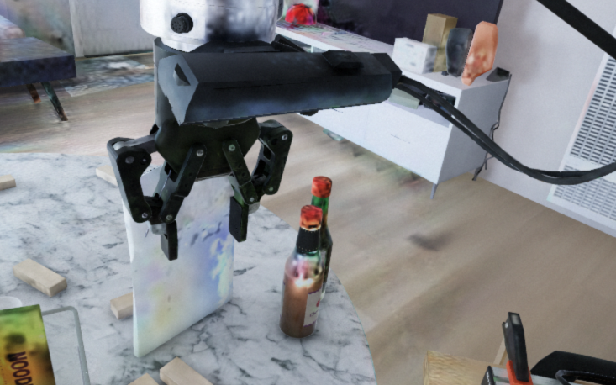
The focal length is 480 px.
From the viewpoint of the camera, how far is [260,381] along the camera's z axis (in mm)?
549

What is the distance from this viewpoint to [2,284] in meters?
0.64

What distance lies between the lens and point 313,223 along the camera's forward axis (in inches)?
21.20

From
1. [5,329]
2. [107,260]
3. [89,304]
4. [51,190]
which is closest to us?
[5,329]

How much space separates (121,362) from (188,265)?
0.13m

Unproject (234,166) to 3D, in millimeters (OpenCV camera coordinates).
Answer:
(-57, -20, 370)

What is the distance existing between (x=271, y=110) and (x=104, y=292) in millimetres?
490

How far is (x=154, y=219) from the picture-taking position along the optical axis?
36.4 centimetres

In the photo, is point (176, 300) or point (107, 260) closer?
point (176, 300)

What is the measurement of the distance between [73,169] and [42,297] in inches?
14.54

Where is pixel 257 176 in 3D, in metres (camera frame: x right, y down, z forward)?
(-0.043, -0.014, 0.416)

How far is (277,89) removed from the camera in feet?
0.86

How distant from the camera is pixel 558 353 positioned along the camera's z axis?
0.67m

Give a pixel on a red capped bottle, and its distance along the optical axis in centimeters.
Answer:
(308, 269), 56.0 centimeters

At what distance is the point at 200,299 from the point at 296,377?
0.500 ft

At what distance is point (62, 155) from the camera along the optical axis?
3.199ft

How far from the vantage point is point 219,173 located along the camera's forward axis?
374mm

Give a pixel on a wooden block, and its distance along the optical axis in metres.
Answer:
(54, 283), 0.629 metres

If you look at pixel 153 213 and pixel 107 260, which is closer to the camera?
pixel 153 213
